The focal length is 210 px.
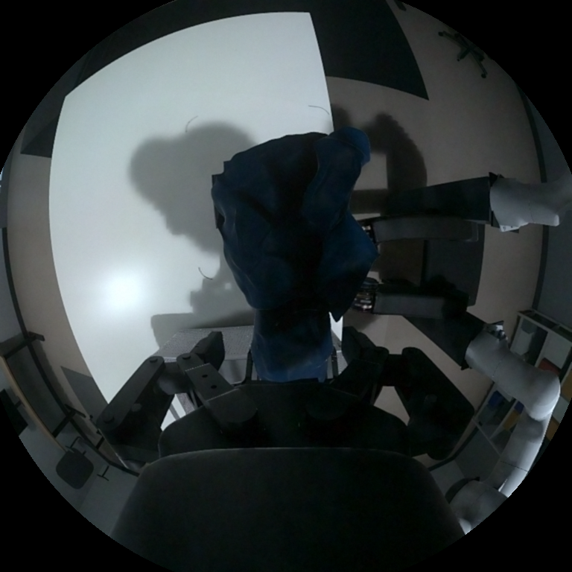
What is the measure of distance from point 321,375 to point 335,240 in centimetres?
12.0

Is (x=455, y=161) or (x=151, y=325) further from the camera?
(x=455, y=161)

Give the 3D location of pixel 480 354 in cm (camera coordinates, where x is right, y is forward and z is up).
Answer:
(63.1, 45.6, -22.2)

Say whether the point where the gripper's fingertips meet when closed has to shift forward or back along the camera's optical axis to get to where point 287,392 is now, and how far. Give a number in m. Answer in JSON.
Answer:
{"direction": "back", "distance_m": 0.076}

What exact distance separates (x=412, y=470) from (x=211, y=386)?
6.9 cm

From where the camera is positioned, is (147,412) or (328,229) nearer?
(147,412)

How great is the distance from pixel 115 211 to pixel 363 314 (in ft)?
4.213

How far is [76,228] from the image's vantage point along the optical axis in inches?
13.33

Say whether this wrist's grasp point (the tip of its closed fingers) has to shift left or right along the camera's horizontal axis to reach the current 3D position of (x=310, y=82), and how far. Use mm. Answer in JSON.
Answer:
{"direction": "right", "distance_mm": 51}

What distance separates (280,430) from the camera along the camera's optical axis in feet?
0.180

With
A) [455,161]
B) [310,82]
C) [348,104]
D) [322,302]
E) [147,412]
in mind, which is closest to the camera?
[147,412]

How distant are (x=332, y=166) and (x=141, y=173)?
42.2 cm

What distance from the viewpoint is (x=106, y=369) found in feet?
1.489

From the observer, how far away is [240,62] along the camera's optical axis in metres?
0.258

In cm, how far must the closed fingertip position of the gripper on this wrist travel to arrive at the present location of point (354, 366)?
7.8

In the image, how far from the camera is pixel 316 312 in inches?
6.29

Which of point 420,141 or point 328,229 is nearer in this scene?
point 328,229

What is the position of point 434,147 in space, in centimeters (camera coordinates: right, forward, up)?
(98.3, 93.9, 91.9)

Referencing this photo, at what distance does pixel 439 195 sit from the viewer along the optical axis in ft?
2.035

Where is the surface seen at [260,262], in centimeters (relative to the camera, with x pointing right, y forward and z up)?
(-1.5, 12.5, 1.4)

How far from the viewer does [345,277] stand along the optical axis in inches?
5.24

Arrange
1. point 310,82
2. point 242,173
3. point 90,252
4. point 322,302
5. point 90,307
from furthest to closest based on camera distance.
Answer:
point 90,307
point 90,252
point 310,82
point 322,302
point 242,173

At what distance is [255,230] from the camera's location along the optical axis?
0.121 m

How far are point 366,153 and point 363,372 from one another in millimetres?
121

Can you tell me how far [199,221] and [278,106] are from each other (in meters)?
0.268

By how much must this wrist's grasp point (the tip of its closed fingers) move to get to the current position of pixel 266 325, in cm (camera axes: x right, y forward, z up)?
(-1.2, 0.6, 0.9)

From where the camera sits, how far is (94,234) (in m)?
0.348
